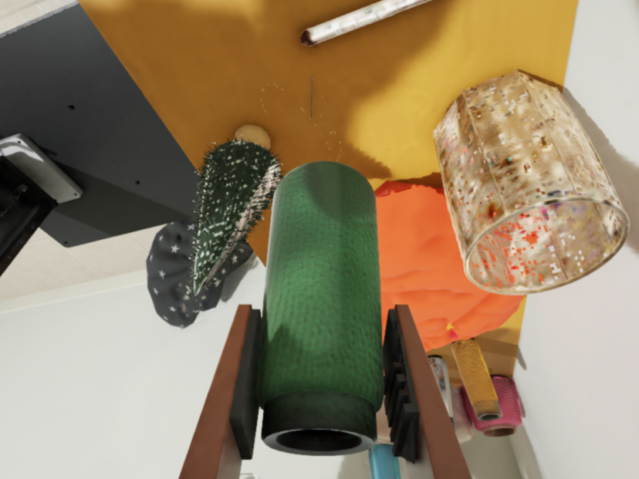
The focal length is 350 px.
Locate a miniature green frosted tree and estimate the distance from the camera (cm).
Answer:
[248, 167], 23.2 cm

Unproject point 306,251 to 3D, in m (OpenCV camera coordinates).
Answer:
(-0.004, 0.004, 0.118)

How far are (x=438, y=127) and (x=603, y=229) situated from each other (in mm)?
129

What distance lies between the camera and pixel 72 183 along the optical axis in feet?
2.631

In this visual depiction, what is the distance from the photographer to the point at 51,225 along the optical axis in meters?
0.916

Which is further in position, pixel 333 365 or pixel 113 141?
pixel 113 141

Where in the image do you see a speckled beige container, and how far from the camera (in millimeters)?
[500,124], 216 millimeters

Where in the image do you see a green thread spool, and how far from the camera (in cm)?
(312,271), 11.3 cm

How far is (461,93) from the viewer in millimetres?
253

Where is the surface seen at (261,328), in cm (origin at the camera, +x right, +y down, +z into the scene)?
(-1.9, 3.0, 11.8)

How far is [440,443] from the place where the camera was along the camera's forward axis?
0.277 feet

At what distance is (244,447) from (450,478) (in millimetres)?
54

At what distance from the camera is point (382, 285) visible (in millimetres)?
347

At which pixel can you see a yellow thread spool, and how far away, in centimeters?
(480,374), 50.0 centimeters

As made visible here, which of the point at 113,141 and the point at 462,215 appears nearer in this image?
the point at 462,215

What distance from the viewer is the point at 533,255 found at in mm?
250

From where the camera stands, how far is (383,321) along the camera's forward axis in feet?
1.371

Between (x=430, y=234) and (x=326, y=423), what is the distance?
24.1cm

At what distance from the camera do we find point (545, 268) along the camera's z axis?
0.240 m

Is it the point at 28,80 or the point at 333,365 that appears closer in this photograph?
the point at 333,365

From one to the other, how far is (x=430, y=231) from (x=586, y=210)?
0.357ft
